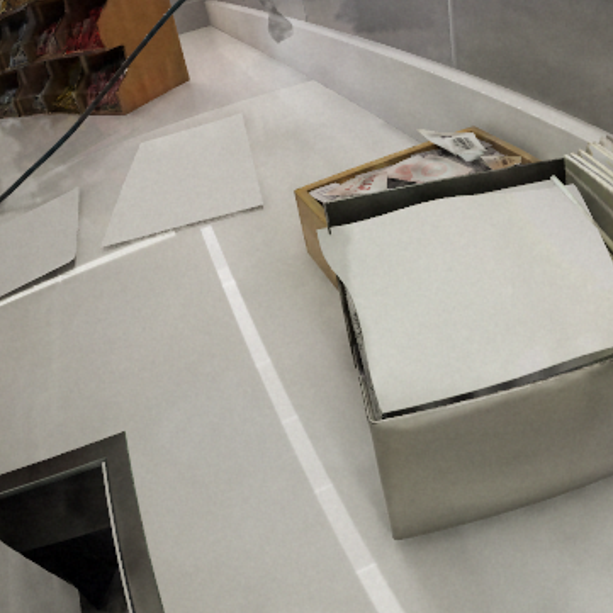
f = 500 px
(1) Is the point at [423, 374] more than 0.1 m from where the picture was taken? Format: JSON
Solution: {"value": true}
(2) For this image, determine the depth of the white paper sheet located at [41, 252]. Measure in metres. Roughly is fine. Format: JSON
Solution: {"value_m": 0.50}
(3) How far would I have to move to get from the steel napkin holder located at [450, 478] to the white paper sheet located at [41, 252] in a straight line, in metres? Roughly is fine. Format: JSON
Solution: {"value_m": 0.50}
